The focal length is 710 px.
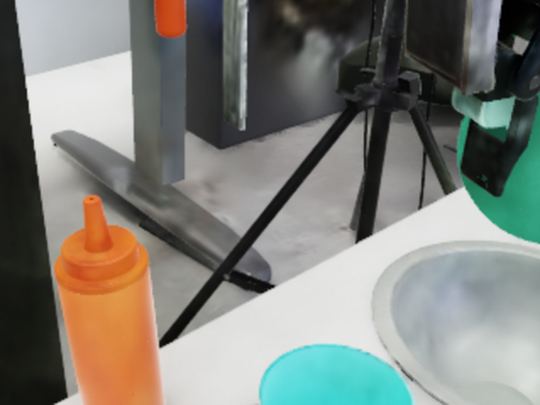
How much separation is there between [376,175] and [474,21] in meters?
0.696

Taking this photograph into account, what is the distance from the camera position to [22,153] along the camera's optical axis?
18.67 inches

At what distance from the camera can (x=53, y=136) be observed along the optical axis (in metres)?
1.499

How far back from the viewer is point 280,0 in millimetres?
1481

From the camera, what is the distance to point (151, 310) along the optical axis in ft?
0.909

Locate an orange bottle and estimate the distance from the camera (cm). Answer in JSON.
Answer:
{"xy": [117, 383], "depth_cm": 27.7}

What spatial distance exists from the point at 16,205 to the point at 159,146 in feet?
2.591

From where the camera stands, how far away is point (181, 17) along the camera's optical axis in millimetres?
482

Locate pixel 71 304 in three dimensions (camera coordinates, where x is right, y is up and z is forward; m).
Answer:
(-0.073, -0.038, 0.260)

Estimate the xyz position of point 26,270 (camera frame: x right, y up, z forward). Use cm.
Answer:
(-17.8, -4.9, 51.4)

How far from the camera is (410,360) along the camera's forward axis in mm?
351

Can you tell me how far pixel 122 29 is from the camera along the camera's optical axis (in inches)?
79.78

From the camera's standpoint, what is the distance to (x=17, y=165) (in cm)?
47.5

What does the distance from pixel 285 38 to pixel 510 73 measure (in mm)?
1352
